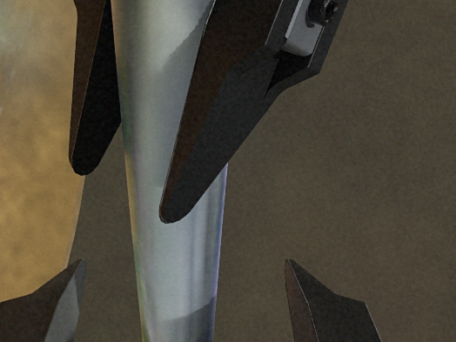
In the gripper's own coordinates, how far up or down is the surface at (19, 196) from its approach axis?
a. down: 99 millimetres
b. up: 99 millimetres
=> a
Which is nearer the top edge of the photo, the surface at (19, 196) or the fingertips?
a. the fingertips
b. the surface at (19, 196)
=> b
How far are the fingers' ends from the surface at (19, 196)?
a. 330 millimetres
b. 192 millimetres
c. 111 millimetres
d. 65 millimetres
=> a
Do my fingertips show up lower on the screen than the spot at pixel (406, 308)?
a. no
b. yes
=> a
